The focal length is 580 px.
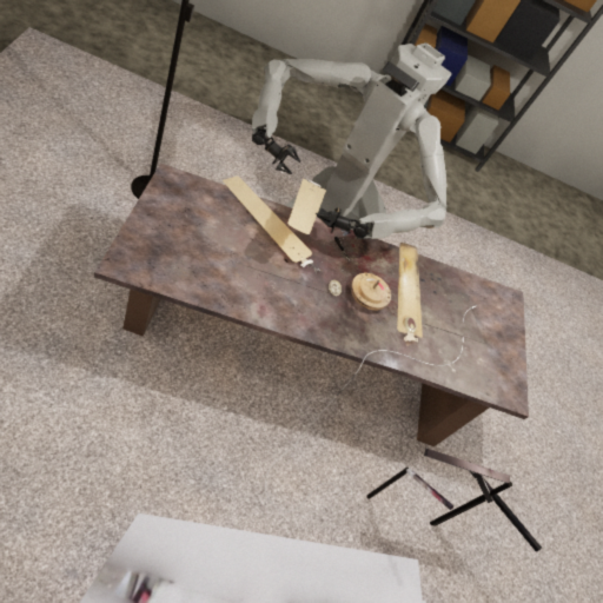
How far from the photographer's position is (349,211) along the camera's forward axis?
342.7 cm

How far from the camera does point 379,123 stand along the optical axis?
9.221ft

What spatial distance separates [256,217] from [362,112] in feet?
2.420

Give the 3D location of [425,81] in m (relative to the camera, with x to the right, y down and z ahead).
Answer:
(0.586, -1.036, 2.731)

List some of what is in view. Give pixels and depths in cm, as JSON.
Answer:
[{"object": "beige fan blade", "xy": [310, 194], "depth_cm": 278.0}, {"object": "tan motor housing", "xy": [366, 292], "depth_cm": 263.7}]

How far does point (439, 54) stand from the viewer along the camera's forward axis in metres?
2.822

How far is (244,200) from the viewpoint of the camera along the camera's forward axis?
2.798m

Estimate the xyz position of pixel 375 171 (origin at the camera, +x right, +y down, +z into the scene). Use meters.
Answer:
(0.403, -0.713, 3.172)

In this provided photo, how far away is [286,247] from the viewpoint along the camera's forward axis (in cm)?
269.9

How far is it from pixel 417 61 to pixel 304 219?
0.980m

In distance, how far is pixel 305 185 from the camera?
2.844 m

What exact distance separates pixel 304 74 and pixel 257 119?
0.388 metres

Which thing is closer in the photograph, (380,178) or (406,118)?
(406,118)

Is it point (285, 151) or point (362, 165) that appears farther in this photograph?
point (362, 165)

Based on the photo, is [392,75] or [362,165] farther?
[362,165]

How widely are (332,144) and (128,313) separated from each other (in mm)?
2302

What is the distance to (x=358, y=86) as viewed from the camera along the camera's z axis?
2852mm

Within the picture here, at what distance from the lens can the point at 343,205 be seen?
330.3 cm
